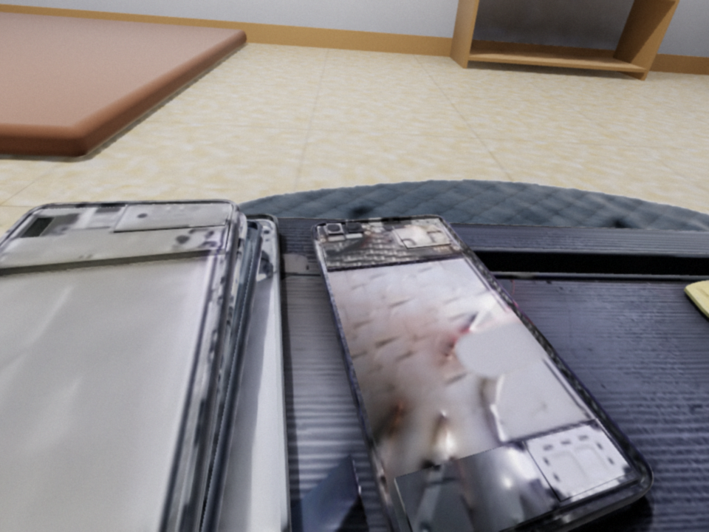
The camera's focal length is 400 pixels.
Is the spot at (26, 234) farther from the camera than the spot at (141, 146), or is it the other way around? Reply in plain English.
Of the spot at (26, 234) and the spot at (141, 146), the one sitting further away is the spot at (141, 146).
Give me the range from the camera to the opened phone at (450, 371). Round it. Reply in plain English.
Along the camera's viewing axis, the opened phone at (450, 371) is 13 cm out.
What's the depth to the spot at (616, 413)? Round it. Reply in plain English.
The distance from the camera to the spot at (616, 413) is 13 cm.
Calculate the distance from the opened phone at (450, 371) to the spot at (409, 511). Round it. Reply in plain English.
Between the opened phone at (450, 371) and the spot at (409, 511), the distance is 5 cm.
